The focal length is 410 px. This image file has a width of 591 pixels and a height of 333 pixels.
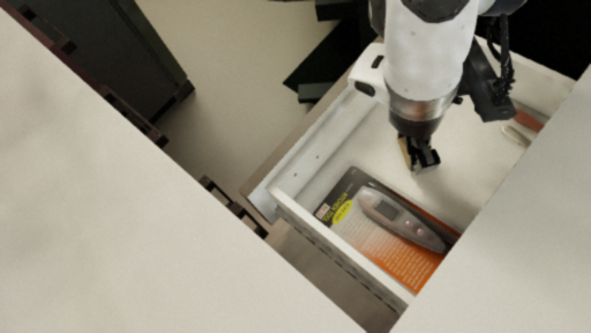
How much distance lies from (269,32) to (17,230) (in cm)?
143.2

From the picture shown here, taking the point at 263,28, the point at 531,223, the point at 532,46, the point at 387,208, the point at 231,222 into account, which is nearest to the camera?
the point at 531,223

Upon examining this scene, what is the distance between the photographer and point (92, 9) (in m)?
1.249

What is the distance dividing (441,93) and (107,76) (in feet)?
4.211

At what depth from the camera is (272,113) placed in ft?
5.381

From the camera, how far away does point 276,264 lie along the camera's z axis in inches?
19.72

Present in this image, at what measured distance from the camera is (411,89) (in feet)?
1.476

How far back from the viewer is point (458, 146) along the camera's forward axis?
67.7 cm

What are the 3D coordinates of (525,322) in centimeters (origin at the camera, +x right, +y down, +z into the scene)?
(23.9, 16.1, 42.4)

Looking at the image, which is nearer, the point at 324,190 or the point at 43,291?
the point at 43,291

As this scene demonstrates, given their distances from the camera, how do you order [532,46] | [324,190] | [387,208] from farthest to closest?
[532,46] → [324,190] → [387,208]

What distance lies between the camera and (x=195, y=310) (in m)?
0.498

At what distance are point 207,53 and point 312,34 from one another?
1.579ft

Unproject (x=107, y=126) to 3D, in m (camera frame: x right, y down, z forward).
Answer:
(-0.296, -0.063, 0.644)

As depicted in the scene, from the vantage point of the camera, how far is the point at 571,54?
1.477 m

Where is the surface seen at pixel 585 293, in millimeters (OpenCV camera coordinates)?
(301, 131, 424)

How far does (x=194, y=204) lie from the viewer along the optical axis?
557 millimetres

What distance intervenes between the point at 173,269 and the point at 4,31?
24.80 inches

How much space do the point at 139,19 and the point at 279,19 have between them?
0.668m

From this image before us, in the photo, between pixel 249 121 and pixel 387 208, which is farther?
pixel 249 121

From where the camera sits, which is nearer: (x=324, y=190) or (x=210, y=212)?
(x=210, y=212)

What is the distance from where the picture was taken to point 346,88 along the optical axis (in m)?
0.643

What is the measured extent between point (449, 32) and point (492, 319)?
29.7 cm
